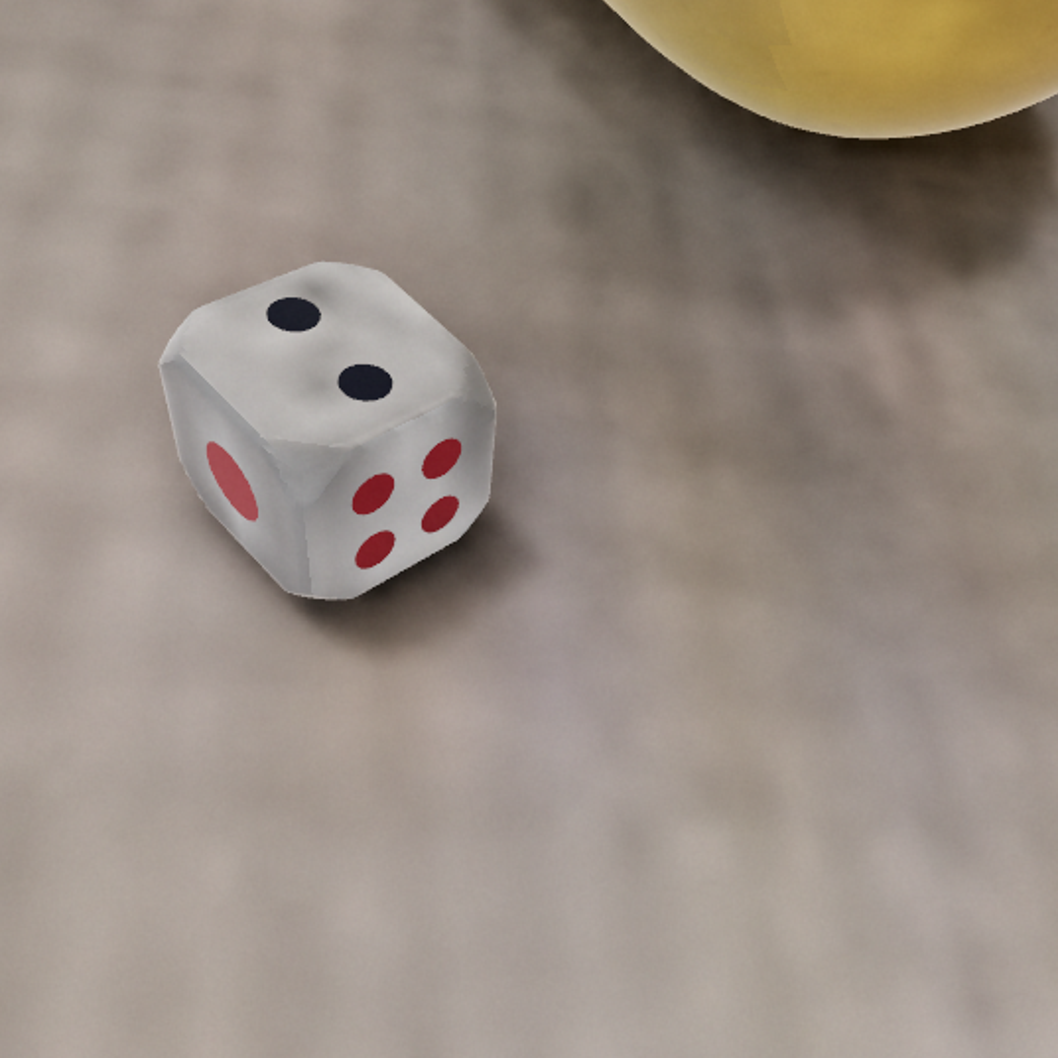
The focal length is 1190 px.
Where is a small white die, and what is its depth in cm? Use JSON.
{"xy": [361, 489], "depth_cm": 7.6}
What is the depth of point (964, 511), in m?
0.104
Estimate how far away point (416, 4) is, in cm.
12.9
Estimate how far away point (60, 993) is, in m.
0.068
